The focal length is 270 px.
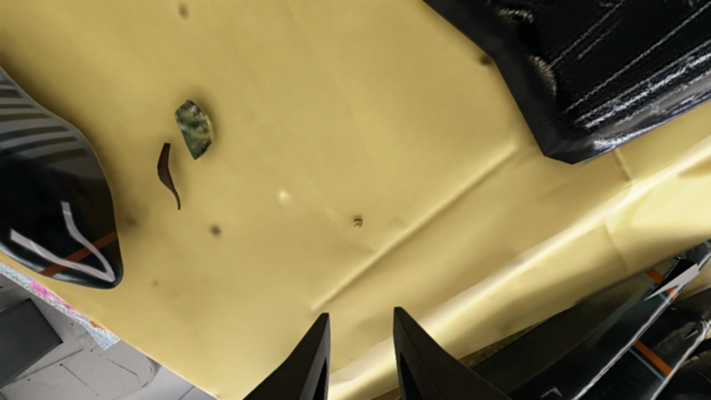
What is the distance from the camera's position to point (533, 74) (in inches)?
4.20

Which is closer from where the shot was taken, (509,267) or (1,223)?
(1,223)

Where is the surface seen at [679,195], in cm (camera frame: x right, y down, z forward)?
(20.6, -0.3, 17.0)

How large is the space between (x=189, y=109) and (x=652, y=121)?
193mm

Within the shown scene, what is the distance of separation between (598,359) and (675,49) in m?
0.207

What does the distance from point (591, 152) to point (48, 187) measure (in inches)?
8.72

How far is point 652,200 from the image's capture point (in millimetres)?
171

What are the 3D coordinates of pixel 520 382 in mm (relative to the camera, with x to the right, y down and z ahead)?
(123, 136, 199)

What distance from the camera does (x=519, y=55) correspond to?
4.13 inches

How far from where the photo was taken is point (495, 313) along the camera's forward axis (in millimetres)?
197

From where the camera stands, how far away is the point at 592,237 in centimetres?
17.8

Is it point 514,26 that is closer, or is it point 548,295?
point 514,26

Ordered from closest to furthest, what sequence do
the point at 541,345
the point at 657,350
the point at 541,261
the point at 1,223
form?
the point at 1,223 → the point at 541,261 → the point at 541,345 → the point at 657,350

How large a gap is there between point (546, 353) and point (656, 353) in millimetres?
115

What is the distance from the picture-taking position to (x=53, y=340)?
22.97 inches

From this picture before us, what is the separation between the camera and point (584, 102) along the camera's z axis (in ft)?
0.348

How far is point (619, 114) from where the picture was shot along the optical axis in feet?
0.351
